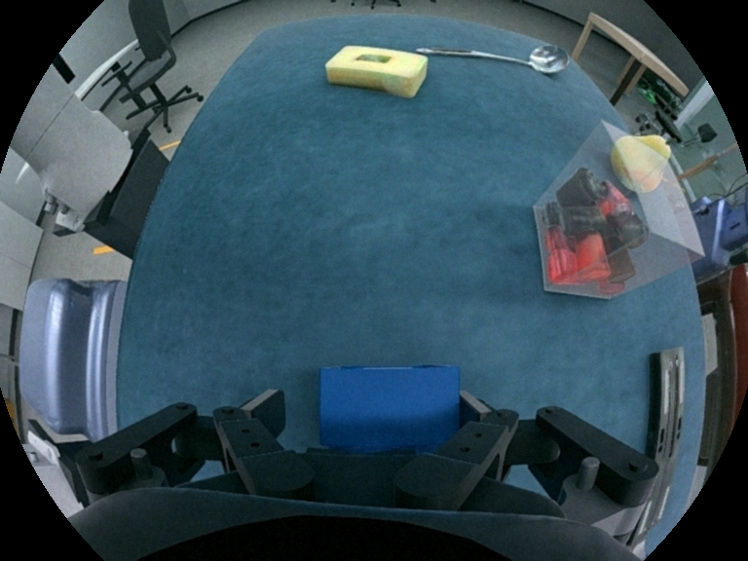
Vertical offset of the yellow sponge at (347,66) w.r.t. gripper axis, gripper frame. A correction of 0.324 m up.
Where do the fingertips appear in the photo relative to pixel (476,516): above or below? In the photo, the fingertips are above pixel (476,516).
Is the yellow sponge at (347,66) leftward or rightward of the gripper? I'm going with left.
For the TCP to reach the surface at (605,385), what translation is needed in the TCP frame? It needs 0.203 m to the right, 0.020 m down and 0.031 m forward.
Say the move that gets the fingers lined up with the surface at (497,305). Needs 0.095 m to the right and 0.055 m up to point at the surface at (497,305).
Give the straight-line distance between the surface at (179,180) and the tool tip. It measures 0.299 m.
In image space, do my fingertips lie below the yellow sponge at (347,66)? Yes.
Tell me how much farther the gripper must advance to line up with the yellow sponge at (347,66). Estimated 0.067 m.
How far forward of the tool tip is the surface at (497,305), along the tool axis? 0.047 m ahead.
